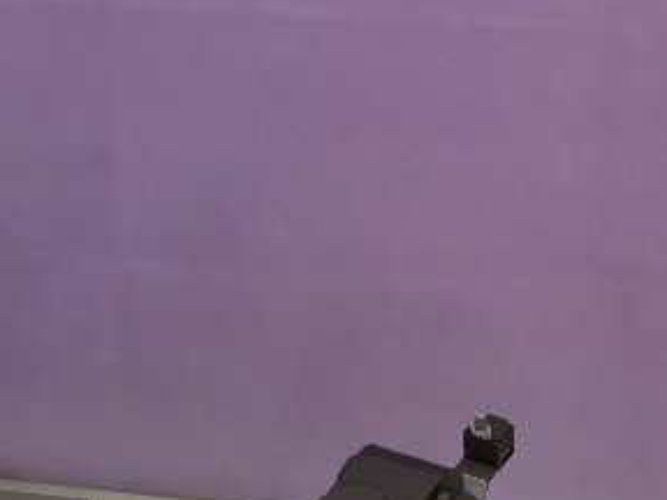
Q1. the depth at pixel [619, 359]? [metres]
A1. 2.36

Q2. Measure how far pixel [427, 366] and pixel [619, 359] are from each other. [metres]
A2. 0.13

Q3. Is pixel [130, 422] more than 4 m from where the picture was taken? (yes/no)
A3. No

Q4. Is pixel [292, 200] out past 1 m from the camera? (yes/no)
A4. Yes

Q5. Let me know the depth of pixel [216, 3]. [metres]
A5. 2.24

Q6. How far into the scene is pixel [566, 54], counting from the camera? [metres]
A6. 2.24

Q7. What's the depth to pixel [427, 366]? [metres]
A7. 2.38

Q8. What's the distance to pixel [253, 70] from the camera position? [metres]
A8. 2.27

